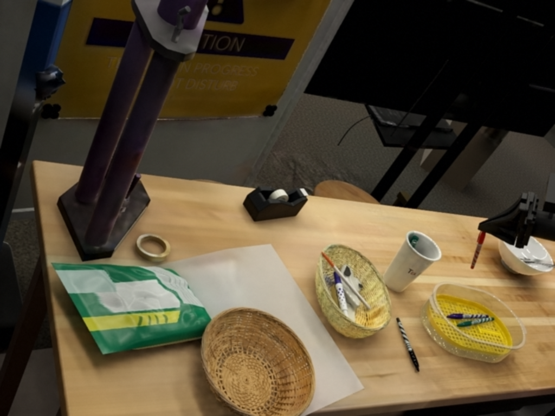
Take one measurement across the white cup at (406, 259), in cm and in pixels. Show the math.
Physical span: about 7.5 cm
Edge pixels: (398, 249), (420, 275)
Span in pixels = sqrt((420 - 398)^2 + (275 - 249)^2) = 34 px
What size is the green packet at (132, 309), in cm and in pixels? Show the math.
Physical span: about 22.3 cm
Edge pixels: (77, 308), (207, 312)
Span in pixels = sqrt((207 - 77)^2 + (312 - 308)^2) = 130 px
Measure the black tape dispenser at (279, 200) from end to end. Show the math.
Physical span: about 15.5 cm
Edge pixels: (243, 205), (306, 197)
Span in pixels = sqrt((306 - 243)^2 + (205 - 197)^2) = 64 px
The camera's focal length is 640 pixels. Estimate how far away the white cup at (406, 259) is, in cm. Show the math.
Distance = focal length * physical span / span in pixels = 640 * 7.5 / 34 = 141.2 cm
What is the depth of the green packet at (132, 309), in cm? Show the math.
Distance = focal length * physical span / span in pixels = 640 * 22.3 / 130 = 109.8 cm
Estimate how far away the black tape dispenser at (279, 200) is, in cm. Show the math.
Distance = focal length * physical span / span in pixels = 640 * 15.5 / 64 = 155.0 cm
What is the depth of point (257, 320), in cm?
116.8
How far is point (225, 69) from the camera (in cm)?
215.3
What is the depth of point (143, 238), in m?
1.250
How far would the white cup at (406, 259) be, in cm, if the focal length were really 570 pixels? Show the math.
Distance = focal length * physical span / span in pixels = 570 * 7.5 / 34 = 125.7 cm
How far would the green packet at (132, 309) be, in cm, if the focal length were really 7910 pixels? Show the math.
Distance = focal length * physical span / span in pixels = 7910 * 22.3 / 130 = 1356.9 cm
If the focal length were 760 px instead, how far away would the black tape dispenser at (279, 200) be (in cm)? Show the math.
Distance = focal length * physical span / span in pixels = 760 * 15.5 / 64 = 184.1 cm
